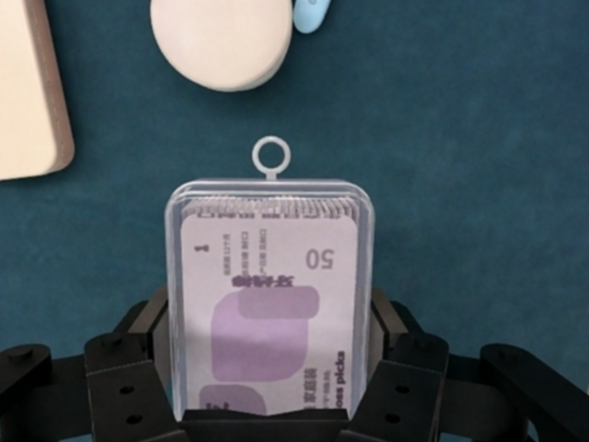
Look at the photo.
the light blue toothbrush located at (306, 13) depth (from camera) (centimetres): 21.0
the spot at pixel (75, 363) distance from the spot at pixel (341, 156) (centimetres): 15.9
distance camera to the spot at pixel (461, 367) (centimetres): 11.0
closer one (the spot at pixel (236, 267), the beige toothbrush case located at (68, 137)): spot at pixel (236, 267)
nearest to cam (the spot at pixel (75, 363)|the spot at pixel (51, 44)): spot at pixel (75, 363)
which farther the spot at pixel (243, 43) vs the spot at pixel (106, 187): spot at pixel (106, 187)
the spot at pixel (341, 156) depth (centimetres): 23.1
